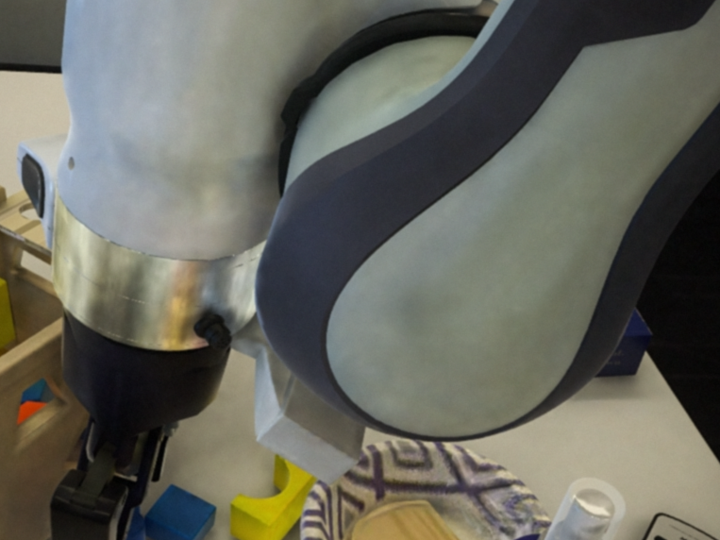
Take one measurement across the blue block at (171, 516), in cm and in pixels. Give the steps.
Actual size ≈ 3.8 cm
Opposite edges: (151, 506), (207, 534)
Size in the image = √((207 - 151)² + (534 - 506)²) = 63 px
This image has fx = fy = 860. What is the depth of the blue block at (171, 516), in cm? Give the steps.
Depth = focal length · actual size / size in the image = 860 · 3.8 / 63 = 51.9 cm
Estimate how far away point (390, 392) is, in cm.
22.1
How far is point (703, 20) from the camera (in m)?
0.176
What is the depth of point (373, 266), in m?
0.206
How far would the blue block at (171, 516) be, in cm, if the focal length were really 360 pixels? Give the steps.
Depth = focal length · actual size / size in the image = 360 · 3.8 / 63 = 21.7 cm
